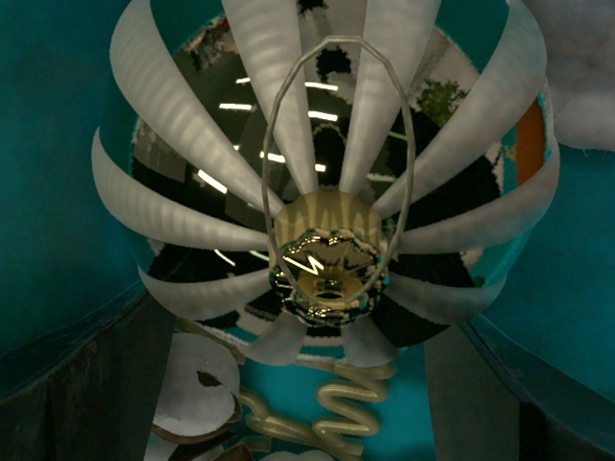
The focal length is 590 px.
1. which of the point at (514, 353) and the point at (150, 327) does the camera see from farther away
the point at (150, 327)
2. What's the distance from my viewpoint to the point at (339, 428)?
roughly 171mm
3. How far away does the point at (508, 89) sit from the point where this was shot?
roughly 67mm
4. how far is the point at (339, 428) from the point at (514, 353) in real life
roughly 83mm
